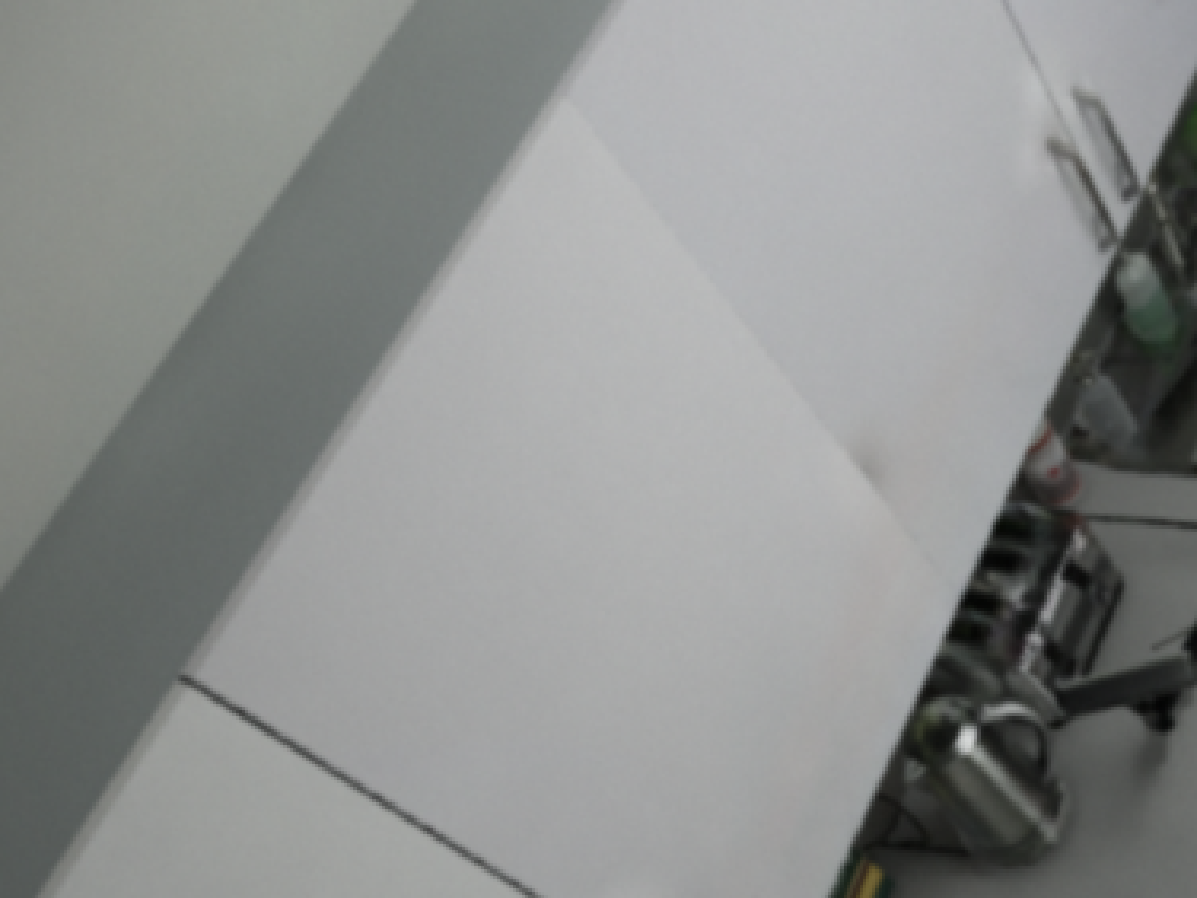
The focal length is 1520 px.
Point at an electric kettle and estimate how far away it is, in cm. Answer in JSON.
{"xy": [991, 819], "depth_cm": 201.5}
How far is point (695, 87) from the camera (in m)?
1.312
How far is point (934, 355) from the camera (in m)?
1.645
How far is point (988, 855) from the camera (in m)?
2.091
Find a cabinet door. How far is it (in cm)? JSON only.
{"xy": [565, 393], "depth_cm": 124.1}
